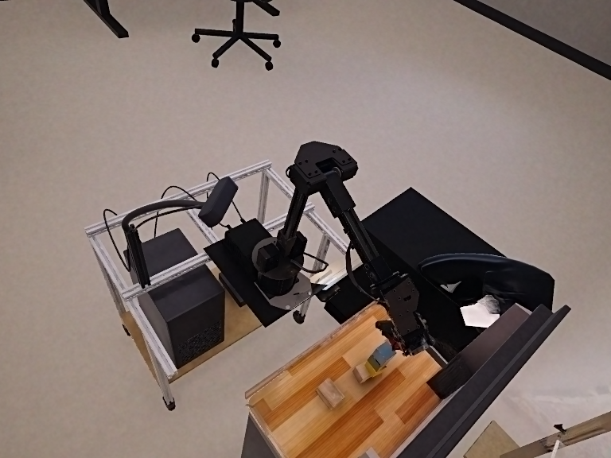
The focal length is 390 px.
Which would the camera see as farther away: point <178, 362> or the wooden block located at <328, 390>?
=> point <178, 362>
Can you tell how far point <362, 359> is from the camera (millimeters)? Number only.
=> 862
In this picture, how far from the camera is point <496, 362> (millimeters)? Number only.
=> 501
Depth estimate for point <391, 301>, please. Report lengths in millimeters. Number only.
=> 553
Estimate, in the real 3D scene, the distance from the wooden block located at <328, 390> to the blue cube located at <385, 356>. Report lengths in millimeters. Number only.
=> 136
